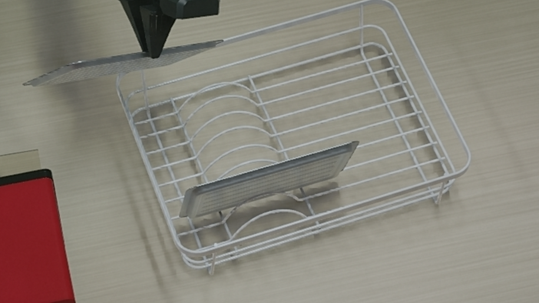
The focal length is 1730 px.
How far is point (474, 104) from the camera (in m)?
2.38
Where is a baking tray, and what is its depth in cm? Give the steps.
Location: (207, 196)
Endpoints: (181, 206), (350, 157)
Apparent span = sqrt((350 - 181)^2 + (206 - 157)^2) = 176 px
Real span: about 22.0 cm
Distance = focal length * real span / apparent span = 1730 * 22.0 / 176 = 216.2 cm
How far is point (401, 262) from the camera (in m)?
2.23
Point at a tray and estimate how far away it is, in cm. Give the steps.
Location: (107, 69)
Endpoints: (36, 77), (209, 49)
Apparent span = sqrt((209 - 36)^2 + (77 - 49)^2) = 175 px
Real span: about 22.4 cm
Distance = focal length * real span / apparent span = 1730 * 22.4 / 175 = 221.4 cm
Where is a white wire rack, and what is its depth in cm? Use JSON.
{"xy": [282, 25], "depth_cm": 232.1}
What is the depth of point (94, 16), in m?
2.44
